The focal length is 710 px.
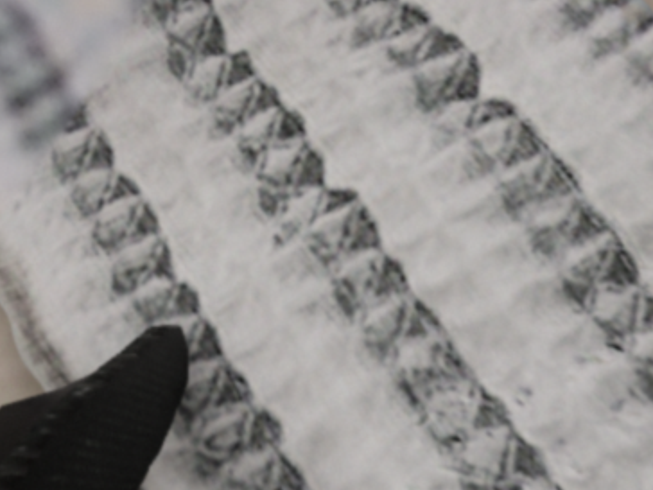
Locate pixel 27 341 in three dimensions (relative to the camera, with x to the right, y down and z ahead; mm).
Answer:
(-54, 18, 136)

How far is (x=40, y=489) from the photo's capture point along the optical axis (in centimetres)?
8.1

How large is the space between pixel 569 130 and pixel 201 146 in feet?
0.240

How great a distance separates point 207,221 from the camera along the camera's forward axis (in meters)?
0.144

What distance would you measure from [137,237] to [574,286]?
8.5cm

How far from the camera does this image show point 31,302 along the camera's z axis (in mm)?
140

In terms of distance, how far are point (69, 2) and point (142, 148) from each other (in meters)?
0.041

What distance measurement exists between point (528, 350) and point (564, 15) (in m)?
0.069

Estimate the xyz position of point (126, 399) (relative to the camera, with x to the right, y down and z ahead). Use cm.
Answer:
(-2.8, 2.2, 10.3)

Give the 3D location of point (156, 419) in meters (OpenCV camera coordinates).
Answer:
(-0.026, 0.027, 0.112)

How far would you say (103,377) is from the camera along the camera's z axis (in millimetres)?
100

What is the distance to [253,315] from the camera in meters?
0.133

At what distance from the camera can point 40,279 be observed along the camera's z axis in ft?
0.467

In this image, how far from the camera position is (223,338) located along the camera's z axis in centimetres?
13.3

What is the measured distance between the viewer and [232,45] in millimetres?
155

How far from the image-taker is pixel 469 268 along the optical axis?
12.5 centimetres

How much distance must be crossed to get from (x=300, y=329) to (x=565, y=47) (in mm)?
75
